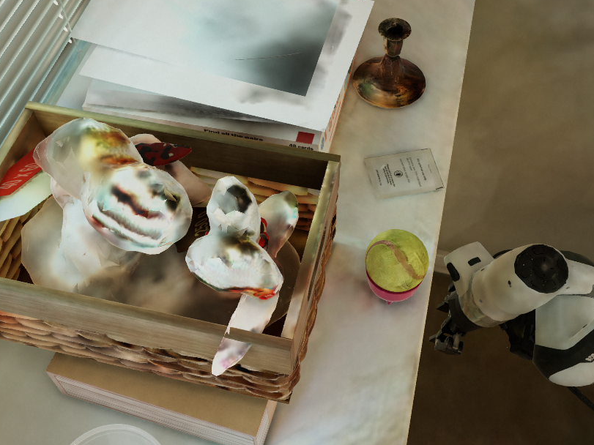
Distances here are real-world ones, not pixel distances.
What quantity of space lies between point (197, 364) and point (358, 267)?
24.9 centimetres

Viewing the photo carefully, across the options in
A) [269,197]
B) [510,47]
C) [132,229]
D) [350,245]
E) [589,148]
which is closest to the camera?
[132,229]

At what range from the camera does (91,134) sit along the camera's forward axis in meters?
0.563

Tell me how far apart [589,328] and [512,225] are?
3.031ft

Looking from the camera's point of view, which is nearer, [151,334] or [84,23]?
[151,334]

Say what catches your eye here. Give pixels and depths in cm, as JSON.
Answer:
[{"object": "wipe packet", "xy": [399, 168], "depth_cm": 86.6}, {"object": "candlestick", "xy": [405, 85], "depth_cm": 93.2}, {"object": "tennis ball", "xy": [396, 253], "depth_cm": 70.6}]

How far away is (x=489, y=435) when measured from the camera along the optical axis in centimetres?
175.4

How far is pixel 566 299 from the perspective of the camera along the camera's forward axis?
1.012 m

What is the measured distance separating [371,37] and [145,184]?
1.844ft

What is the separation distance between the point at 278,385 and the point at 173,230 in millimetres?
158

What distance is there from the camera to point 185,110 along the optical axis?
781 millimetres

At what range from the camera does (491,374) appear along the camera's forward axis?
1842mm

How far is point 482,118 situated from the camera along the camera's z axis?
5.070ft

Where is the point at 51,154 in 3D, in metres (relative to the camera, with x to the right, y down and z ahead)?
(-0.192, -0.054, 0.571)

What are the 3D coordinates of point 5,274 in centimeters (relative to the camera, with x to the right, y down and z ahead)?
(-27.4, 4.9, 68.4)

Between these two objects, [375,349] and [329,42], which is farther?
[329,42]

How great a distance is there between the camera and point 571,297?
39.80 inches

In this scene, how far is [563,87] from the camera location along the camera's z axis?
143.0cm
